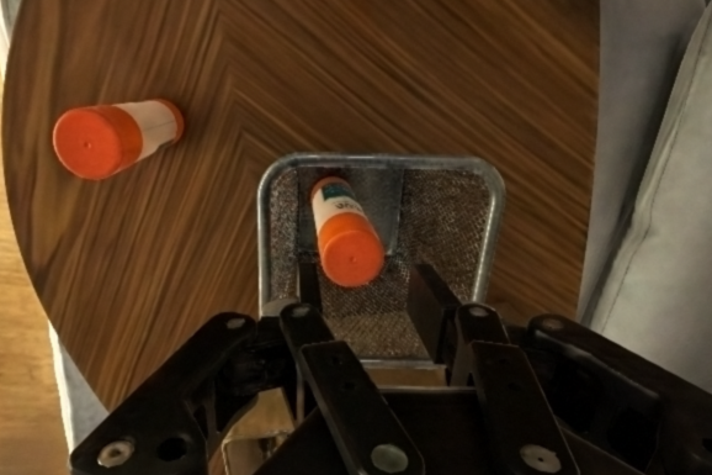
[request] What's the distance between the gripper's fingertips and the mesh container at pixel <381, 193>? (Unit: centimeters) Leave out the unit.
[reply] 12.4
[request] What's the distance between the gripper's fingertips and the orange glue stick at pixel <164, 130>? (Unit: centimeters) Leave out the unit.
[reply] 13.4
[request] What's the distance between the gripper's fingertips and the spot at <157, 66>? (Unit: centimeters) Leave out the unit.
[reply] 18.3
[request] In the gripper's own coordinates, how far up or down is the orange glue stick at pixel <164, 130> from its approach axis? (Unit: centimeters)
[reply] 5.2 up
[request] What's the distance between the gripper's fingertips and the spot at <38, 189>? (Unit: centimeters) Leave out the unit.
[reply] 22.9
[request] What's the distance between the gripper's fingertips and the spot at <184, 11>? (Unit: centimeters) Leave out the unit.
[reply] 18.7
